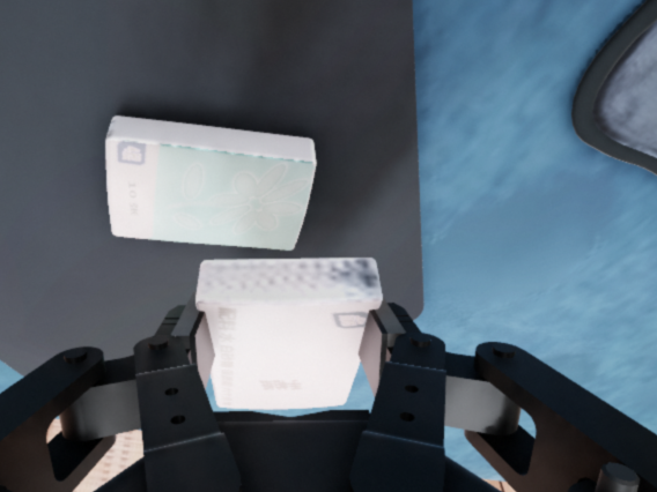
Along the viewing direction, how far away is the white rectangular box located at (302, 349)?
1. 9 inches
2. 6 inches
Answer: 2
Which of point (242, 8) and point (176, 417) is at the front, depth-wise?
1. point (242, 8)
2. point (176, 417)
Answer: 2
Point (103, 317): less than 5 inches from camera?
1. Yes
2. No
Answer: 2
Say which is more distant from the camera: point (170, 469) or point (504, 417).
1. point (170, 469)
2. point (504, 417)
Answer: 2
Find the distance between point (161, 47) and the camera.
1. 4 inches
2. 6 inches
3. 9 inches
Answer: 2
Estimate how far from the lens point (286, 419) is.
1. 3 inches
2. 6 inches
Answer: 1
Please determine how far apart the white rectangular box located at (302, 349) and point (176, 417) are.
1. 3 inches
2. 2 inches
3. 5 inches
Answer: 1
